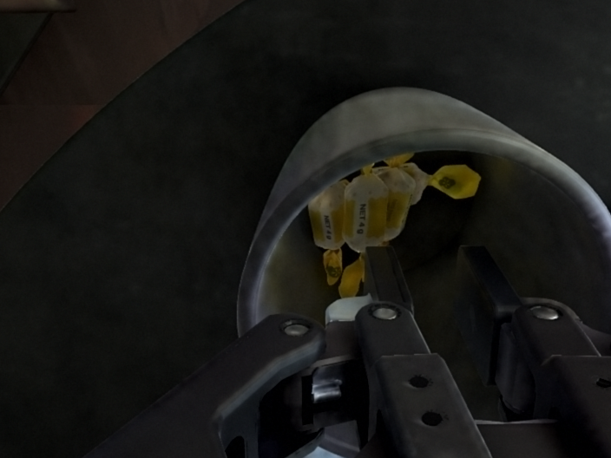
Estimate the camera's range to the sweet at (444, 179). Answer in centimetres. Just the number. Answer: 22.0
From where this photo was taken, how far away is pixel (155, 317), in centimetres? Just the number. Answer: 26.1
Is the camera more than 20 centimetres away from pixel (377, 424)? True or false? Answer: False.
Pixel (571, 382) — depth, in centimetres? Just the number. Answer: 9.7
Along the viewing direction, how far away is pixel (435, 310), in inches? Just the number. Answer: 8.5
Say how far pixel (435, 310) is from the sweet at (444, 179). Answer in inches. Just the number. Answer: 1.8
